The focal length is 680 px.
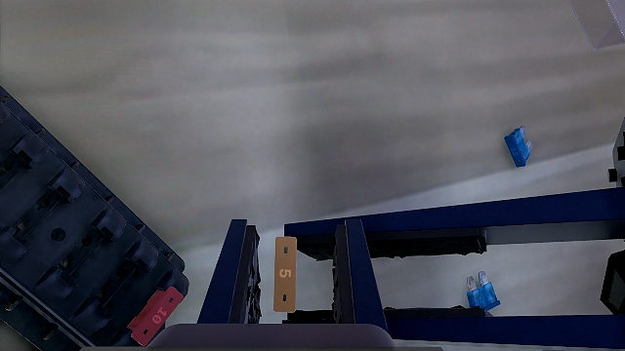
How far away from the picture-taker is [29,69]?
0.735 feet

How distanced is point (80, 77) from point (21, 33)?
0.023 metres

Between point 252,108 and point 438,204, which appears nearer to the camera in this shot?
point 252,108

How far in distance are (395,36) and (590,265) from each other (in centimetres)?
19.4

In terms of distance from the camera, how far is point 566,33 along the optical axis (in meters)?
0.407

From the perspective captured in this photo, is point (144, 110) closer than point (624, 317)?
No

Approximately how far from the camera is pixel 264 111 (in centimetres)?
27.7

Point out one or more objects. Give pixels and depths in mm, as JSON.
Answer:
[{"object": "orange fuse", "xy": [285, 275], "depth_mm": 171}, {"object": "blue fuse", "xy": [513, 138], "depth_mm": 362}, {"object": "red fuse", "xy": [163, 307], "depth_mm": 207}]

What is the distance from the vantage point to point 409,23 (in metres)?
0.329

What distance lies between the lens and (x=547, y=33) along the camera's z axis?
15.55 inches

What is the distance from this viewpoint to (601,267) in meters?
0.414

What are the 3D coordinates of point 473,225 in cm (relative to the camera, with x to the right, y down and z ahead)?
(4.0, 1.2, 16.8)

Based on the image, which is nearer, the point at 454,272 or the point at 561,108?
the point at 454,272

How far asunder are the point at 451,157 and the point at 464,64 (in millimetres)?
50

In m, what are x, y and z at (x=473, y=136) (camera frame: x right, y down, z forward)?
(0.083, -0.020, 0.352)

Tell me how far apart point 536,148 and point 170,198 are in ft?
0.733

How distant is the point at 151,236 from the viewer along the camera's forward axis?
9.44 inches

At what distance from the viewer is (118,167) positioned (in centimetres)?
24.0
